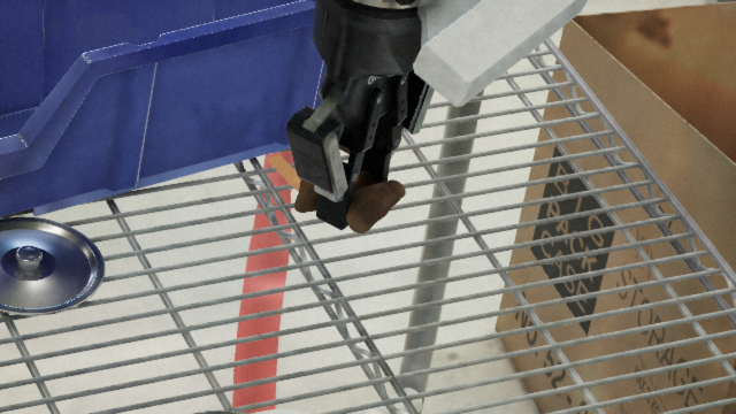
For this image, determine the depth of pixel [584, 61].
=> 2.78 m
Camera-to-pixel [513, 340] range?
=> 2.99 m
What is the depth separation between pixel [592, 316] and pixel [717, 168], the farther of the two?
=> 0.60 m
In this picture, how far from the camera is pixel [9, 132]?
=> 2.01 m
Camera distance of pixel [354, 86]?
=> 1.78 m
